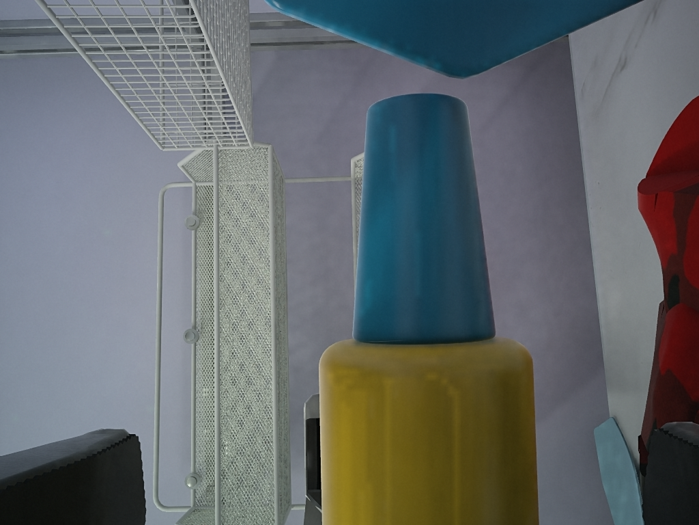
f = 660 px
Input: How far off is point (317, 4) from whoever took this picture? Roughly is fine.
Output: 7 centimetres
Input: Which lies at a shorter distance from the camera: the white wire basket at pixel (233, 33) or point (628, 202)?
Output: The white wire basket at pixel (233, 33)
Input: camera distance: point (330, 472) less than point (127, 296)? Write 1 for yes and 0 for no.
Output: 1
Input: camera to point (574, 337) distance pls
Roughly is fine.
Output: 70 centimetres
